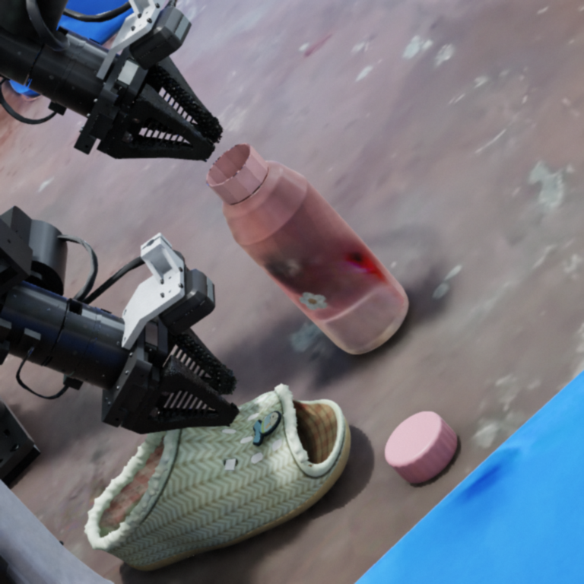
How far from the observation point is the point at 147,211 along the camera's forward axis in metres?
2.375

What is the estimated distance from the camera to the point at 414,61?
221.7 cm

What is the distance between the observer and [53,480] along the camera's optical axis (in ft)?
6.923

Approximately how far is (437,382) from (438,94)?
16.43 inches

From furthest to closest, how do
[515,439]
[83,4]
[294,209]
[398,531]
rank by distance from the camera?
[83,4] > [294,209] > [398,531] > [515,439]

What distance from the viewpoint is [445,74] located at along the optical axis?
2157 mm

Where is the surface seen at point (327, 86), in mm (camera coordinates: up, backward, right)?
(210, -2303, 36)

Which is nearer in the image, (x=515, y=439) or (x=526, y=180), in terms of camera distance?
(x=515, y=439)

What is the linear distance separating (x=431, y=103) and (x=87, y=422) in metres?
0.445

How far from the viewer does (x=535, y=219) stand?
1.882m

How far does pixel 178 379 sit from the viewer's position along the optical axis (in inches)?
68.23

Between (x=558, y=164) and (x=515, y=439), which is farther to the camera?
(x=558, y=164)

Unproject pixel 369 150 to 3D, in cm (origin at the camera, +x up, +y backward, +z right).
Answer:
(13.4, -215.1, 7.4)

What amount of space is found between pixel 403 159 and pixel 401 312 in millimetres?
244

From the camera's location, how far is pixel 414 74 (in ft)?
7.214

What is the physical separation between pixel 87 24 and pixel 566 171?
101.0 cm

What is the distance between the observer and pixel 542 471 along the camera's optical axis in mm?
1117
